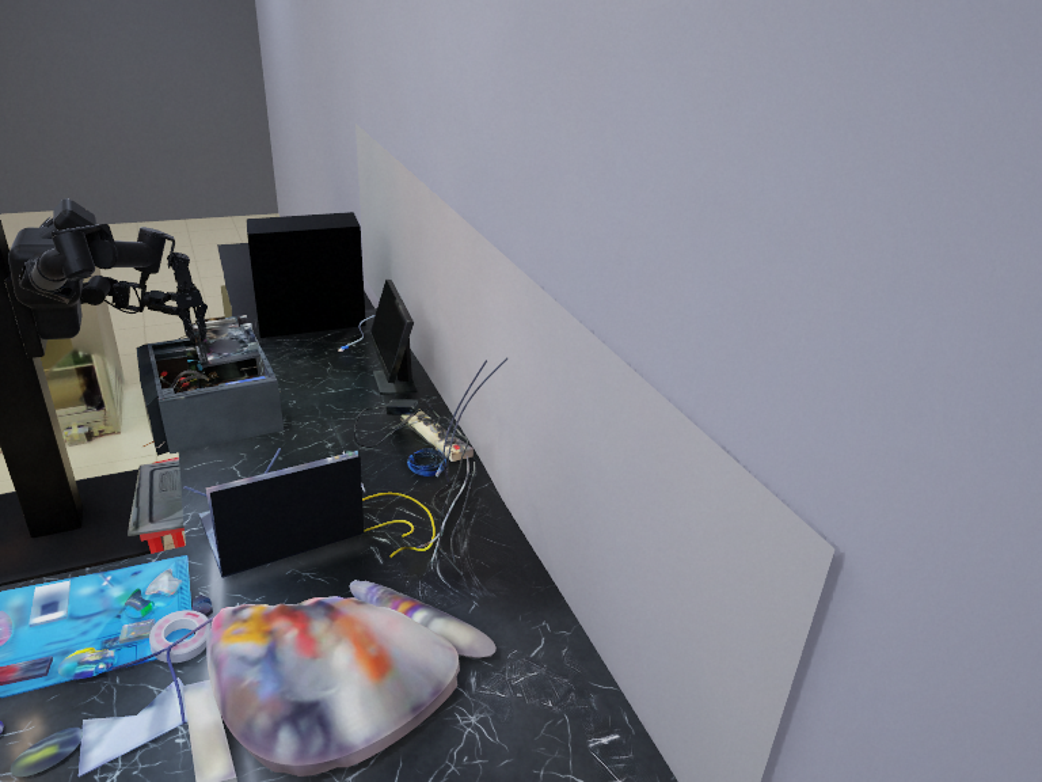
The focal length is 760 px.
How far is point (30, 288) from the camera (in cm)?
220.8
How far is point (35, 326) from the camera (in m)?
2.41
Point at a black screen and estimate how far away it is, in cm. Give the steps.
Pixel: (270, 527)
Edges: (206, 535), (362, 496)
Size in pixels = sqrt((362 - 206)^2 + (535 - 496)^2) = 161 px
Real size ≈ 42.2 cm
Depth = focal length * real size / size in pixels = 760 * 42.2 / 161 = 199.2 cm
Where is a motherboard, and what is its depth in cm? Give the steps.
Pixel: (234, 344)
Edges: (195, 345), (253, 334)
Size in pixels = sqrt((253 - 195)^2 + (345 - 334)^2) = 59 px
Real size ≈ 18.6 cm
Depth = focal length * real size / size in pixels = 760 * 18.6 / 59 = 239.6 cm
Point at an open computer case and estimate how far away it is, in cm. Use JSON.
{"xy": [175, 403], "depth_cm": 221.7}
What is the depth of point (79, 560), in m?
2.66
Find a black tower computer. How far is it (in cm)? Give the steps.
Pixel: (305, 292)
Edges: (302, 215), (313, 332)
Size in pixels = sqrt((313 - 302)^2 + (332 - 215)^2) = 118 px
Real size ≈ 46.2 cm
Depth = focal length * real size / size in pixels = 760 * 46.2 / 118 = 297.6 cm
